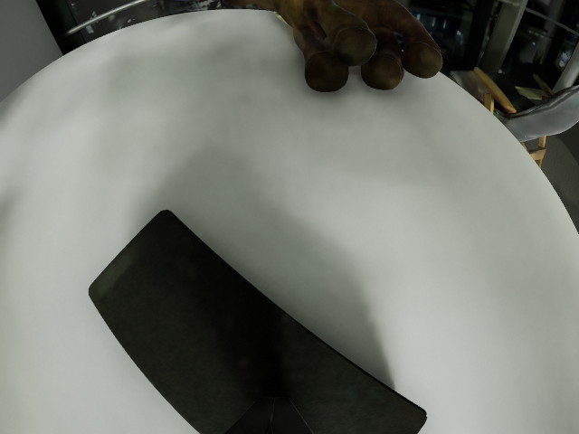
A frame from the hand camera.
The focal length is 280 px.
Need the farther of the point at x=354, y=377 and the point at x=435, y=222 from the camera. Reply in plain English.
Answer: When the point at x=354, y=377 and the point at x=435, y=222 are compared by camera distance, the farther is the point at x=435, y=222.
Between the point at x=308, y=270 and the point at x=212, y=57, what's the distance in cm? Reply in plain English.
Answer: Taking depth into account, the point at x=308, y=270 and the point at x=212, y=57 are 21.3 centimeters apart.
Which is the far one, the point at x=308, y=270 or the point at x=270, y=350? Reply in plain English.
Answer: As for the point at x=308, y=270 and the point at x=270, y=350, the farther away is the point at x=308, y=270.
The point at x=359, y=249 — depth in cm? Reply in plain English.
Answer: The z-distance from the camera to the point at x=359, y=249 is 12.5 centimeters.
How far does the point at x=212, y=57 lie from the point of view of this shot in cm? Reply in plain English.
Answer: The point at x=212, y=57 sits 21.9 centimeters from the camera.
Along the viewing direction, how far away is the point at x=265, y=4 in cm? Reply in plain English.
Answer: From the lens, the point at x=265, y=4 is about 22.0 centimeters away.
